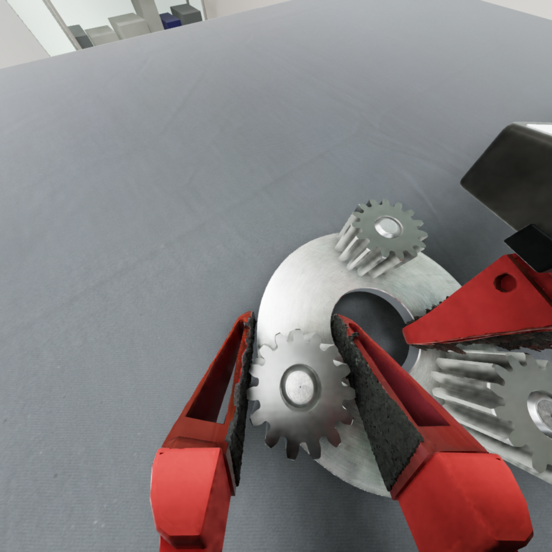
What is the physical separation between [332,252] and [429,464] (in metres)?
0.096

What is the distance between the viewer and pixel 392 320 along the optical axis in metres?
0.126

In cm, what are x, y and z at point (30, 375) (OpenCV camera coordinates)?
(-16.3, 6.6, 10.7)

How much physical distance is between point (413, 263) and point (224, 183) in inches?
7.33

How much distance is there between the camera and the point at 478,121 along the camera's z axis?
0.227m

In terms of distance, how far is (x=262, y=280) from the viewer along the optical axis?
0.135 m

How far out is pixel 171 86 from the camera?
0.242 m

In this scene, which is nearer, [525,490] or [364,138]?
[525,490]

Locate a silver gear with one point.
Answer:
(364, 253)

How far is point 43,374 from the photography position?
4.25 inches

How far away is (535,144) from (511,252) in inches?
8.08

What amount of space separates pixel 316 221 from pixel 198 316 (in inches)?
5.28

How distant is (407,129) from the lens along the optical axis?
21.7 centimetres

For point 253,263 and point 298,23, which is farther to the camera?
point 298,23

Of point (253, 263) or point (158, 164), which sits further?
point (158, 164)

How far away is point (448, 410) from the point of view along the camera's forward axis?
77 millimetres

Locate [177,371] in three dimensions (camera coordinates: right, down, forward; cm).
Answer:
(-6.7, 6.5, 11.0)

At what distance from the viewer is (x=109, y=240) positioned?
0.478 feet
